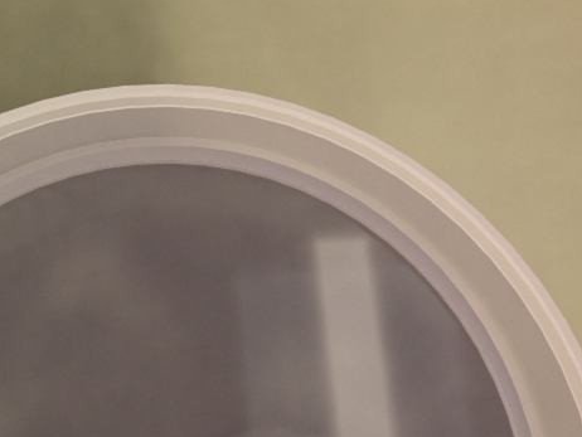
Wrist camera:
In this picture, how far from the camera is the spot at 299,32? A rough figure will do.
Roughly 16 centimeters.
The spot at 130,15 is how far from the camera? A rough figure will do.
Roughly 15 centimeters.
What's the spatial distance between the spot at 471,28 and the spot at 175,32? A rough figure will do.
Roughly 5 centimeters.
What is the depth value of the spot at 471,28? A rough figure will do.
Roughly 16 centimeters.
